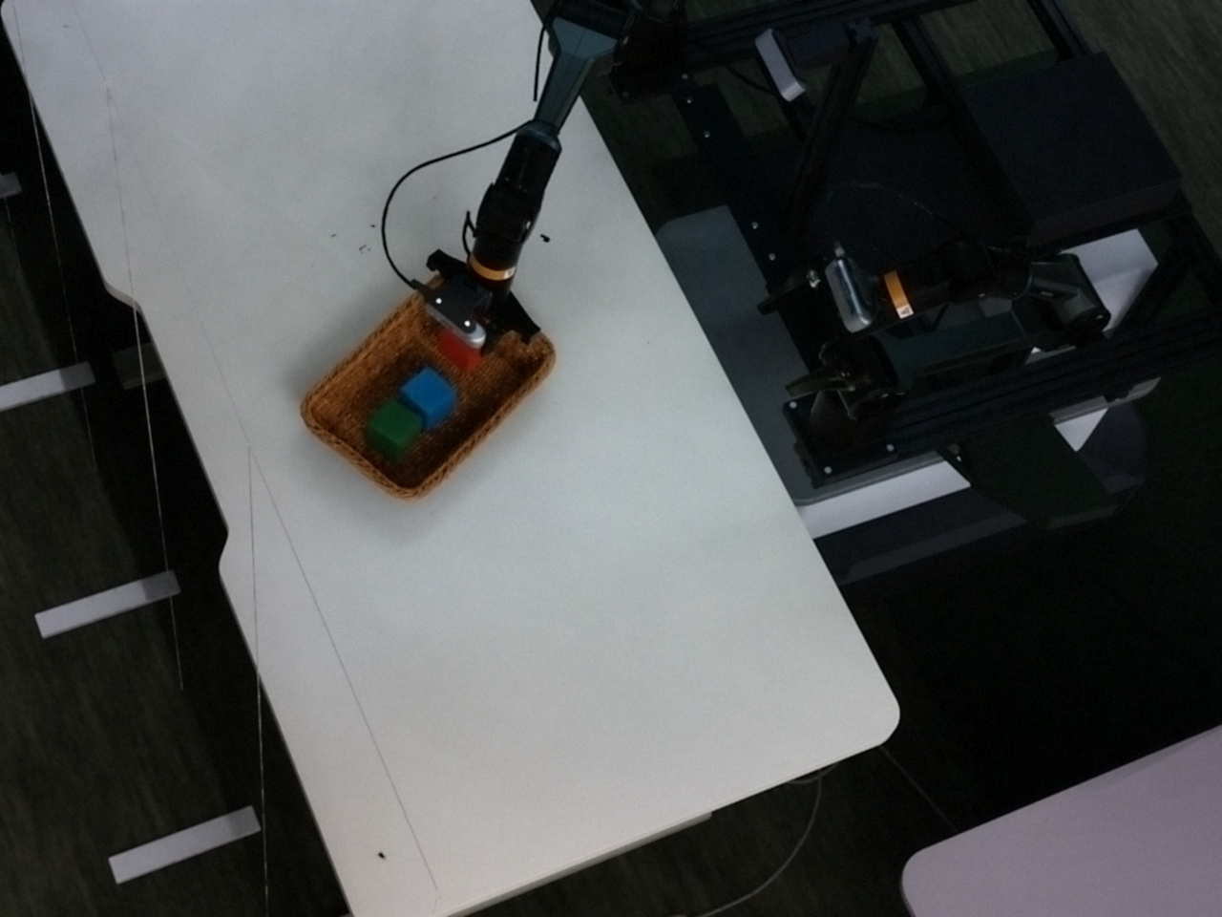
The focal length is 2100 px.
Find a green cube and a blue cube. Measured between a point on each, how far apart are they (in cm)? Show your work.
Green cube: pixel (386, 424), depth ≈ 254.4 cm
Blue cube: pixel (425, 403), depth ≈ 256.6 cm
Difference in the image plane ≈ 5.3 cm
Depth difference = 256.6 - 254.4 = 2.2 cm
Straight-line distance = √(difference in the image plane² + depth difference²) = √(5.3² + 2.2²) = 5.7 cm
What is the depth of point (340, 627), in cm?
248.3
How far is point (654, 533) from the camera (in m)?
2.60
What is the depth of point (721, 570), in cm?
258.5
